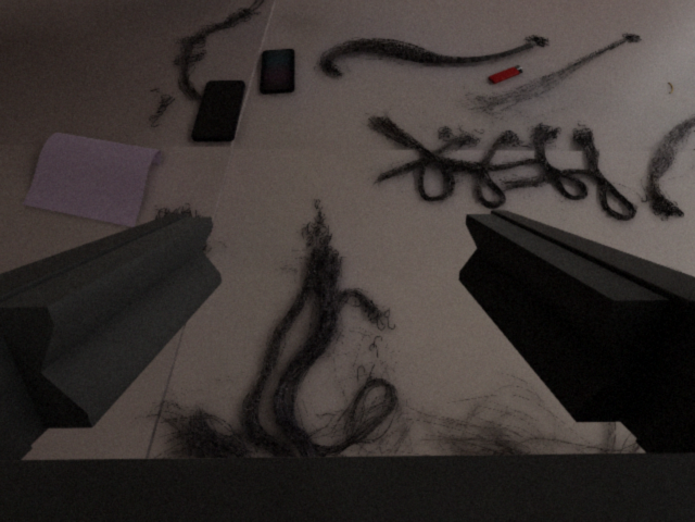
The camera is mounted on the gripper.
Input: Which sits in front relative to the camera, pixel column 547, row 432 or the black phone at pixel column 211, row 112?
Output: Pixel column 547, row 432 is closer.
Input: Roughly how far is pixel column 547, row 432 from the black phone at pixel column 211, row 112 in the actual scene (mm)?
Output: Just about 736 mm.
Input: how far away is pixel column 694, row 191 from pixel column 437, row 150
Give it in mm.
Output: That's roughly 417 mm.
